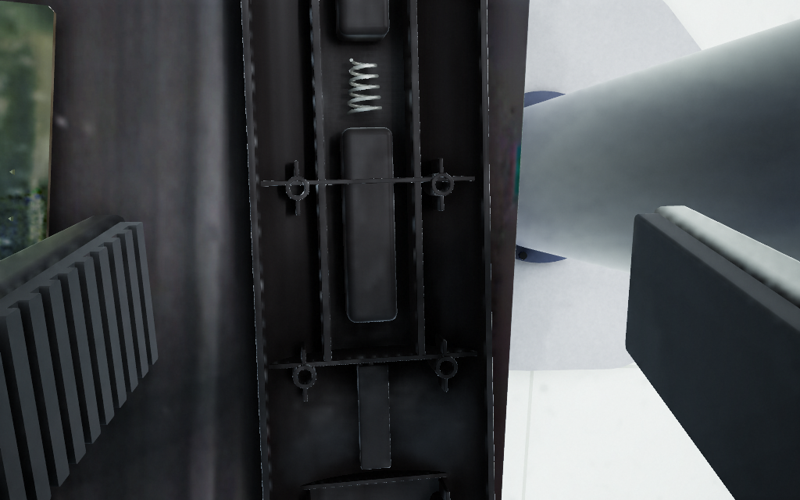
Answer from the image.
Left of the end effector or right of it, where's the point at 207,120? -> left
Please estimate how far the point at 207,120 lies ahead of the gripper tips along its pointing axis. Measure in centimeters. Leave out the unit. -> 3.8
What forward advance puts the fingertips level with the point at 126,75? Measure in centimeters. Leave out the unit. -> 3.7
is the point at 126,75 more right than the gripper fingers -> Nope.
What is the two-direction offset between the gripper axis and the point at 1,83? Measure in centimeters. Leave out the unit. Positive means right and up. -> [-6.9, 2.6]
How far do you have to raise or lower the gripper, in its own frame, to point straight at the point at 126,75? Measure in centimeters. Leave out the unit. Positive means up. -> 2.7
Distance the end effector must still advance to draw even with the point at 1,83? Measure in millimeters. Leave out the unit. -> 26
